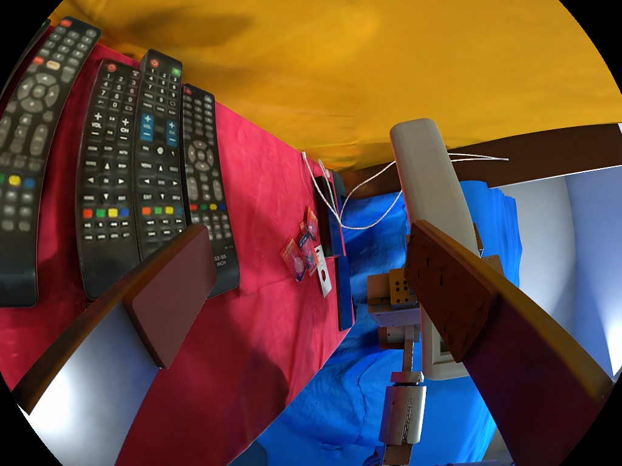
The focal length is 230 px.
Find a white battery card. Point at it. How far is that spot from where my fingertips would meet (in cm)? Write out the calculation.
Where the fingertips would meet: pixel (308, 253), depth: about 7.8 cm
White battery card: pixel (321, 258), depth: about 43.3 cm
Forward = object depth - fingertip depth = 43.3 - 7.8 = 35.5 cm
Right of the fingertips: about 1.9 cm
Down from the fingertips: about 4.0 cm
Total distance = sqrt(forward^2 + right^2 + down^2) = sqrt(35.5^2 + 1.9^2 + 4.0^2) = 35.8 cm
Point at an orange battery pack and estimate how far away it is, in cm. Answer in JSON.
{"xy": [307, 244], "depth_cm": 38.1}
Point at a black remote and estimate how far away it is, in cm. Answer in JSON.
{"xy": [106, 204], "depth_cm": 10.5}
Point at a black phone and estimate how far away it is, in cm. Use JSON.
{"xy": [342, 275], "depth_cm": 50.9}
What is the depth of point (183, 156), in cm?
17.6
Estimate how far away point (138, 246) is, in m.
0.126
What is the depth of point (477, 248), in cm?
13.2
